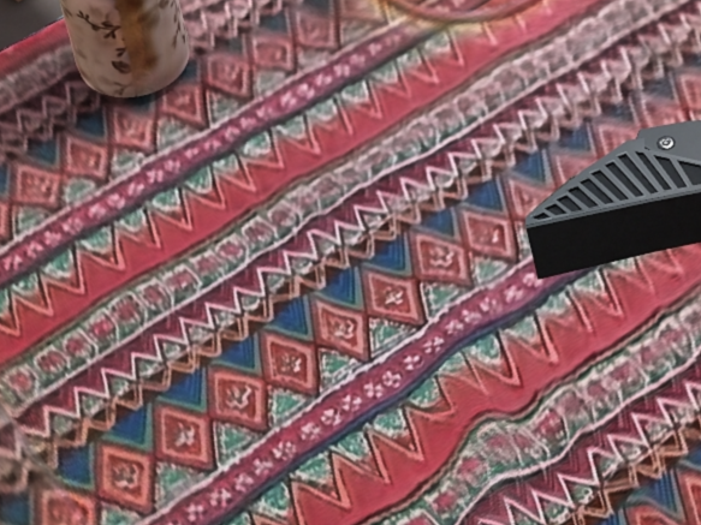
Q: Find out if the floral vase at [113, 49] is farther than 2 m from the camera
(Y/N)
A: N
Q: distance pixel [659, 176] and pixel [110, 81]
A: About 0.498 m
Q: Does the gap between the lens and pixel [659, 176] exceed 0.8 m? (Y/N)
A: N
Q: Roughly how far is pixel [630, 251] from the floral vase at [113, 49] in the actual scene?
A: About 0.473 m
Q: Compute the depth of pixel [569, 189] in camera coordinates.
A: About 0.431 m
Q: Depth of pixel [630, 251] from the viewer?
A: About 0.440 m
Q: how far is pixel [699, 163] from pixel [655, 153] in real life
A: About 0.014 m
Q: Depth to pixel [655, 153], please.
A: About 0.432 m
